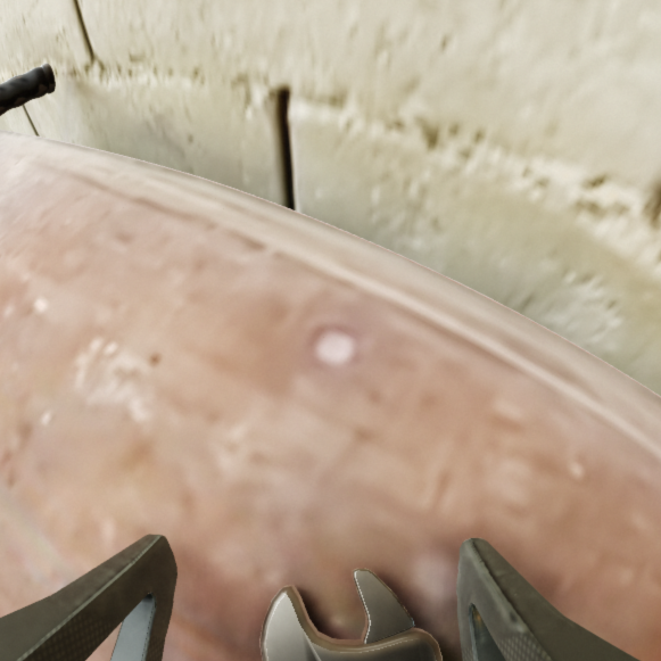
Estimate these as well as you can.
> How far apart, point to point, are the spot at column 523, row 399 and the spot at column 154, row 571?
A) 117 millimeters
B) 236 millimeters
A
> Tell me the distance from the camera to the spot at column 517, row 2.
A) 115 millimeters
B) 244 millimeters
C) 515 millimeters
A
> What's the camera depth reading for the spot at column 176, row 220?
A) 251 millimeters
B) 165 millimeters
B
